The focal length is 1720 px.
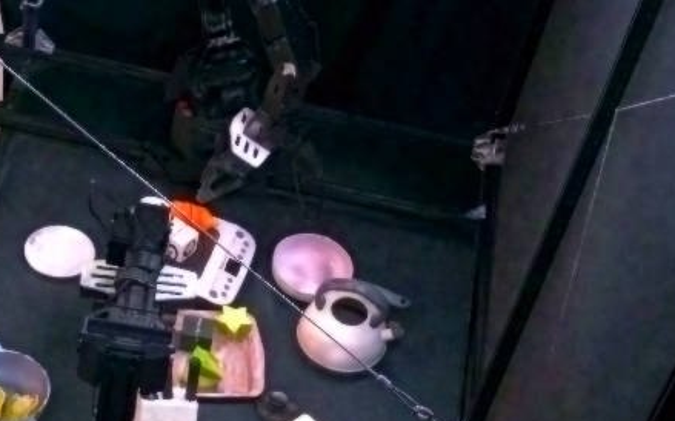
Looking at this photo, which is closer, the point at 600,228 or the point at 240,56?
the point at 600,228

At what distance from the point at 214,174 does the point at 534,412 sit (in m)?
0.65

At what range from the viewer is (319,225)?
257.1 centimetres

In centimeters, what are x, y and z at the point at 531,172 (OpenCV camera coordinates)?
(26.3, -5.0, 238.4)

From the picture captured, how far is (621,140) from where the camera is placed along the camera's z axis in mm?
1825

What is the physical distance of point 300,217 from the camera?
2.58 meters

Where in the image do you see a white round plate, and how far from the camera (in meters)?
(49, 241), 2.441 meters

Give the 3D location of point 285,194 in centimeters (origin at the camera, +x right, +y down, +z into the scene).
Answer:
(-7.9, -2.4, 260.6)

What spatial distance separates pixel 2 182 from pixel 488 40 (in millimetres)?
750

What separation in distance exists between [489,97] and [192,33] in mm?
471

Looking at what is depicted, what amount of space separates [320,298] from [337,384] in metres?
0.12

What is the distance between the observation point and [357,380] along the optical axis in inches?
93.59

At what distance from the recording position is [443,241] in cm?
259.9

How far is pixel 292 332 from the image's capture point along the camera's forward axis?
7.924 ft

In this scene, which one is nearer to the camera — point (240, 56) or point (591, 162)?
point (591, 162)

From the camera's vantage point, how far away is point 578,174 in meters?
1.94

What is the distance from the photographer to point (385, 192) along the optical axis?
264.9 cm
